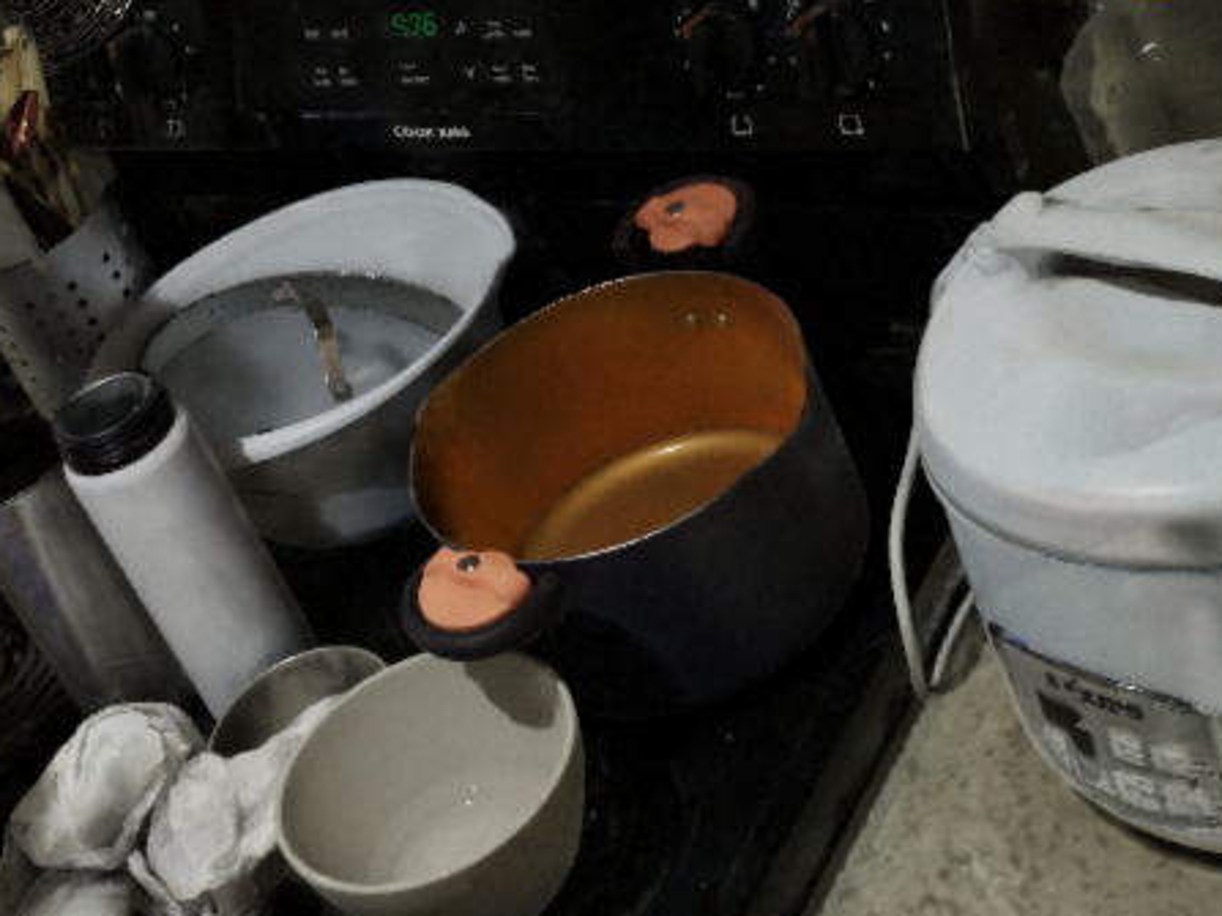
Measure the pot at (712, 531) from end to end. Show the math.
Physical size: about 23.2 cm
Edge pixels: (433, 535), (825, 393)
Size in the image = sqrt((825 - 433)^2 + (535 - 393)^2) = 417 px
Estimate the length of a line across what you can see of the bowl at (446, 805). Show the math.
Physical size: about 15.7 cm
Edge pixels: (274, 799), (585, 799)
Size in the image = 585 - 274 = 311 px
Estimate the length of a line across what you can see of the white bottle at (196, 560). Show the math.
Physical size: about 19.4 cm
Edge pixels: (89, 383), (263, 672)
Size in the image = sqrt((263 - 89)^2 + (672 - 383)^2) = 337 px
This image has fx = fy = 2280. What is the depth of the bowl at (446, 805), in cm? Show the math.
Distance from the camera = focal length * physical size / size in the image = 2280 * 15.7 / 311 = 115.1 cm
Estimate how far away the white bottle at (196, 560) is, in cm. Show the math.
Distance from the camera = focal length * physical size / size in the image = 2280 * 19.4 / 337 = 131.3 cm
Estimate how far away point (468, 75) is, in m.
1.450
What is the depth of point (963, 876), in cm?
110.5
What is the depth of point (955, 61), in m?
1.242
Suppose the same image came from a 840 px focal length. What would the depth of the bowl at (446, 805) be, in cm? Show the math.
Distance from the camera = focal length * physical size / size in the image = 840 * 15.7 / 311 = 42.4 cm
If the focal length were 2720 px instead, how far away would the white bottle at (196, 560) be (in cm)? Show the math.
Distance from the camera = focal length * physical size / size in the image = 2720 * 19.4 / 337 = 156.6 cm
